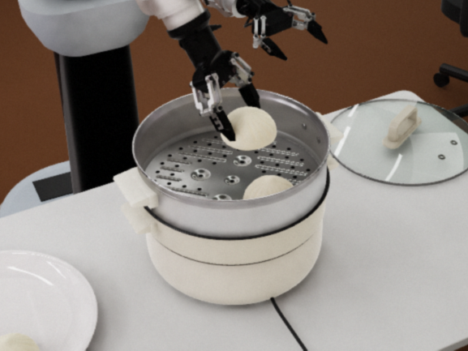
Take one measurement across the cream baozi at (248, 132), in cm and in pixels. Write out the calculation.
Physical size ≈ 6.5 cm
Opposite edges: (248, 107), (248, 150)
Size in pixels = 150 − 107 = 43 px
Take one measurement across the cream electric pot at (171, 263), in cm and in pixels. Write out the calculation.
Physical size ≈ 24.7 cm
Opposite edges: (158, 271), (317, 259)
Size in pixels = √((317 − 158)² + (271 − 259)²) = 159 px
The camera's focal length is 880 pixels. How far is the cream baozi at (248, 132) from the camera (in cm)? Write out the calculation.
Distance = focal length × physical size / size in pixels = 880 × 6.5 / 43 = 133.0 cm
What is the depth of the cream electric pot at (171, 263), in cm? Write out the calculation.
Distance = focal length × physical size / size in pixels = 880 × 24.7 / 159 = 136.7 cm
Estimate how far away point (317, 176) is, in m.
1.278
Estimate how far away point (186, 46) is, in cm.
128.1
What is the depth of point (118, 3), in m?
1.713
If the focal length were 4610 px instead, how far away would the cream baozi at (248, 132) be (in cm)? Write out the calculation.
Distance = focal length × physical size / size in pixels = 4610 × 6.5 / 43 = 696.9 cm
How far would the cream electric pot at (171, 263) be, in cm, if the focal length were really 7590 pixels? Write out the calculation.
Distance = focal length × physical size / size in pixels = 7590 × 24.7 / 159 = 1179.1 cm
